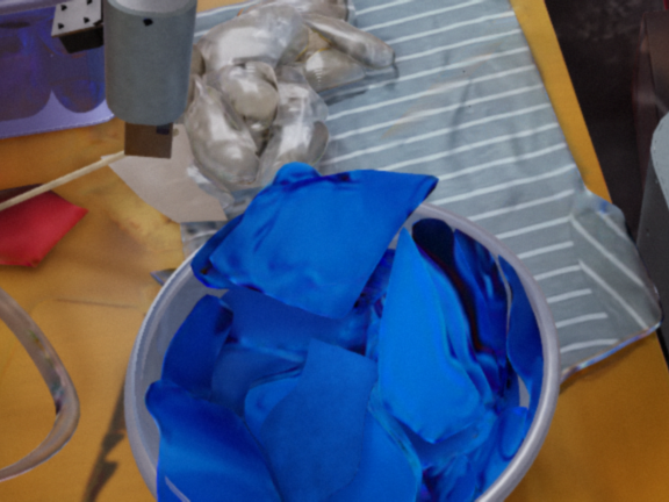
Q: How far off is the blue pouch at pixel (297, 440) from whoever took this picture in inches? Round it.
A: Roughly 28 inches.
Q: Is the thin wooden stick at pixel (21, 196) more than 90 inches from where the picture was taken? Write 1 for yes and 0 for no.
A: 0
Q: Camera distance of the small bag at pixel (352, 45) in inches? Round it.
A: Roughly 37 inches.
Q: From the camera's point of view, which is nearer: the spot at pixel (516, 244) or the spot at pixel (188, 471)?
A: The spot at pixel (188, 471).
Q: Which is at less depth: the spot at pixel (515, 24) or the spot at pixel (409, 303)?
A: The spot at pixel (409, 303).
